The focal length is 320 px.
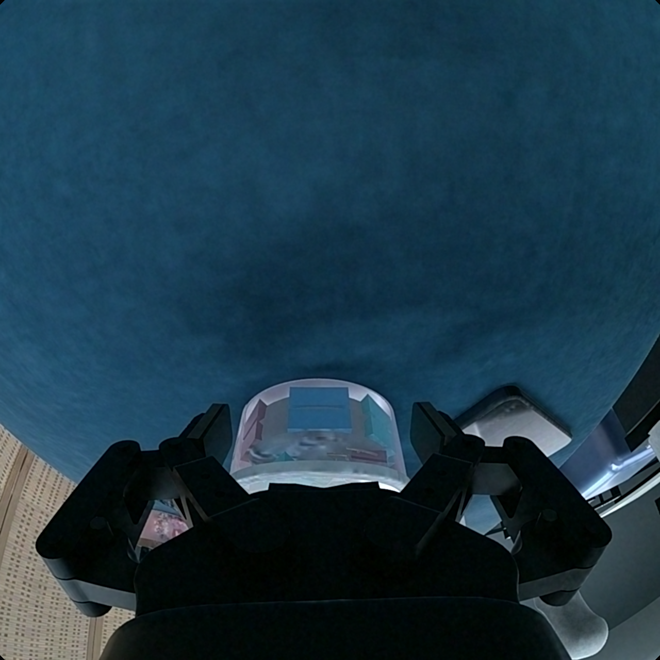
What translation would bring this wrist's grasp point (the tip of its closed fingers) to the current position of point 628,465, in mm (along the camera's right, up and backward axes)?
(537, -199, -205)

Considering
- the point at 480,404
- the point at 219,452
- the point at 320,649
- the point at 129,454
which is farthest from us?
the point at 480,404

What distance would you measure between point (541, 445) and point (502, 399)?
12.3 cm

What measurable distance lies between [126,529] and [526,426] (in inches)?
10.05

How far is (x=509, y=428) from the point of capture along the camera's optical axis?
20.7cm

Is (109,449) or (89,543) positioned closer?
(89,543)

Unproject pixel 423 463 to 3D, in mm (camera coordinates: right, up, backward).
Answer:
(40, -57, -124)

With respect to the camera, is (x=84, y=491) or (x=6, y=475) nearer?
(x=84, y=491)

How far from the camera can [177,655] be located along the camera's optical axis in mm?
16

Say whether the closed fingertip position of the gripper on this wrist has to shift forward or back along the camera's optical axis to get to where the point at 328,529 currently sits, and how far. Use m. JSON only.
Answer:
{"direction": "back", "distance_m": 0.086}

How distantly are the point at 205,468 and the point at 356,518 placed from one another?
4.1 centimetres

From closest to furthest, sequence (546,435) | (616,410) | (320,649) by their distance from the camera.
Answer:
(320,649) < (546,435) < (616,410)

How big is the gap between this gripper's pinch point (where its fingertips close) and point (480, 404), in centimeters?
11.4

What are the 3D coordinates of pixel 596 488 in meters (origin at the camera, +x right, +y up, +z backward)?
(0.514, -0.305, -0.410)

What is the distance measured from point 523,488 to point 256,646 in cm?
9.0

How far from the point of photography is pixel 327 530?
0.063 metres

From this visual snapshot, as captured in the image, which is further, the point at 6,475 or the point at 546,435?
the point at 6,475

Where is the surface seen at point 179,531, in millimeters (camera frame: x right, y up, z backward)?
(-225, -301, -374)

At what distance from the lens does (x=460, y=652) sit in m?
0.016

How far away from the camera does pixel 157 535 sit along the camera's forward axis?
34.8 cm

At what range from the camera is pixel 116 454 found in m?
0.083

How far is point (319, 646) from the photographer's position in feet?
0.057

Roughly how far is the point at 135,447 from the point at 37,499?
38.80 inches

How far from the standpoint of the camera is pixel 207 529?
0.197 ft

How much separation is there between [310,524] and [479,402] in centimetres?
16.7

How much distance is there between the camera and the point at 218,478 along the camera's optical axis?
0.072 meters

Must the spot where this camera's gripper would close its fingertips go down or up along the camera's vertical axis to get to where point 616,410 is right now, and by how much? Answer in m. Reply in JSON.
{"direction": "down", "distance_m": 0.081}
